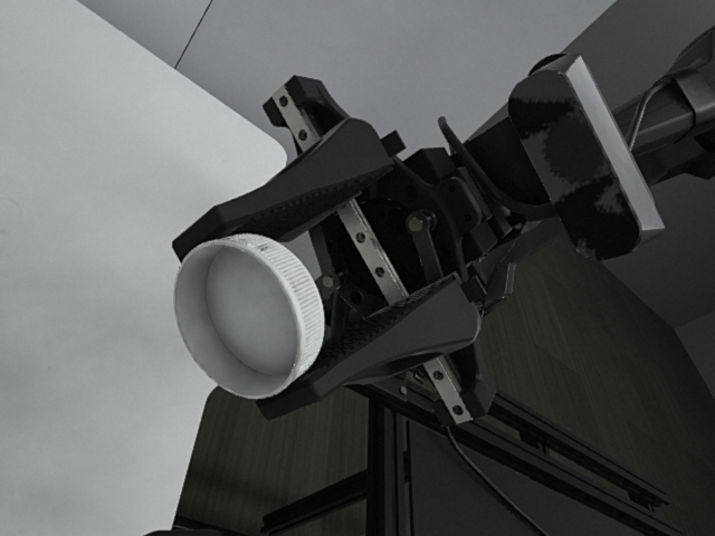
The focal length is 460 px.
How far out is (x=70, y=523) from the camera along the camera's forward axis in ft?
0.96

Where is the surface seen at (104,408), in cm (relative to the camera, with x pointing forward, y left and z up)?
(34.4, 18.7, -10.4)

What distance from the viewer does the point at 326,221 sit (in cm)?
19.4

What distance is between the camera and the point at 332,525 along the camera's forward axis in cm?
126.8

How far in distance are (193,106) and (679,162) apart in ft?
1.83

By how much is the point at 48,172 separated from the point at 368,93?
0.44 meters

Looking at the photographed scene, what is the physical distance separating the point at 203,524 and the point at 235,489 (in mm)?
192

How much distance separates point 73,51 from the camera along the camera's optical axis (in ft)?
1.73

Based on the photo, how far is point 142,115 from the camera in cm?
54.6

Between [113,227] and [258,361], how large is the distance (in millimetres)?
376

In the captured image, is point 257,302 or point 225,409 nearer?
point 257,302

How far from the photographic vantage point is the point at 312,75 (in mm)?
671

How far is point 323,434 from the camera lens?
1418 mm

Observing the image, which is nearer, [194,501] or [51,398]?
[51,398]

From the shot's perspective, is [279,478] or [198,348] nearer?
[198,348]

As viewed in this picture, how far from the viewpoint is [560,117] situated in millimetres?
158

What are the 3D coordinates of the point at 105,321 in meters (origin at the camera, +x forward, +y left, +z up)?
(0.381, 0.206, -0.043)
